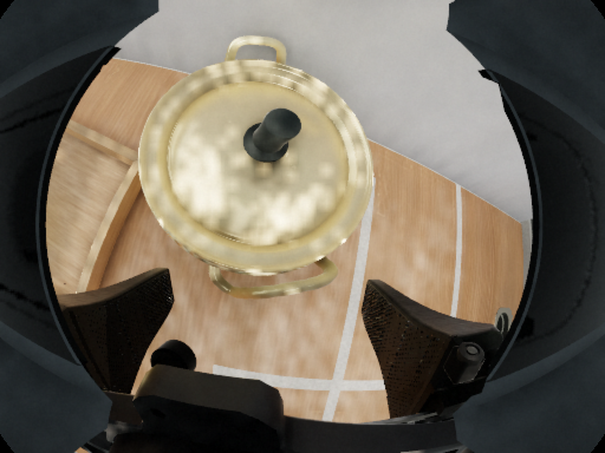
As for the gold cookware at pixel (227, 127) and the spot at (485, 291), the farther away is the spot at (485, 291).
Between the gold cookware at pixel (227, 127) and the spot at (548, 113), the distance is 16 centimetres.
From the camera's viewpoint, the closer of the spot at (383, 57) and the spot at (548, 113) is the spot at (548, 113).
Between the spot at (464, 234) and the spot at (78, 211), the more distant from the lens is the spot at (464, 234).
